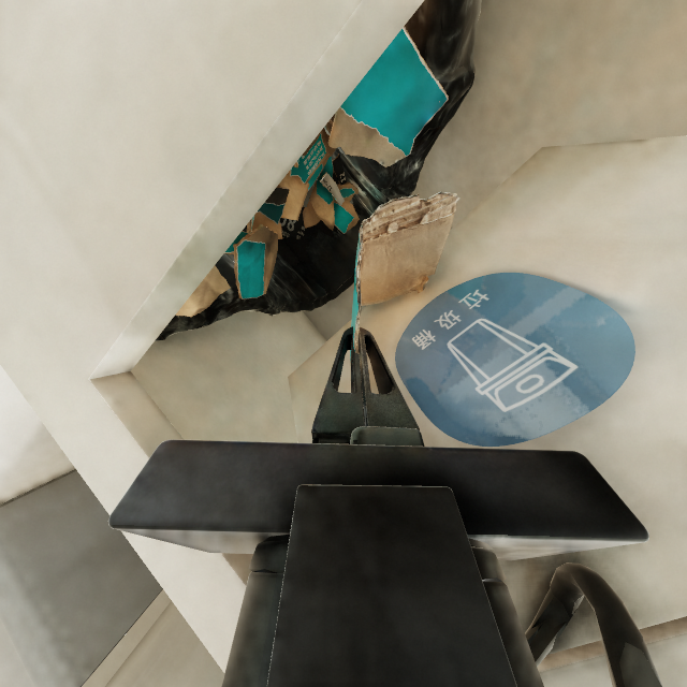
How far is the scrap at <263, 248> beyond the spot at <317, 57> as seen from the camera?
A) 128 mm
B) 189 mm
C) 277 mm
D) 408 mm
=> A) 128 mm
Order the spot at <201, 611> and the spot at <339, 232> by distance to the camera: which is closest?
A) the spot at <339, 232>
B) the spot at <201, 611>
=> B) the spot at <201, 611>
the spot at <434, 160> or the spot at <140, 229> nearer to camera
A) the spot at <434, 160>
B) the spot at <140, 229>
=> B) the spot at <140, 229>
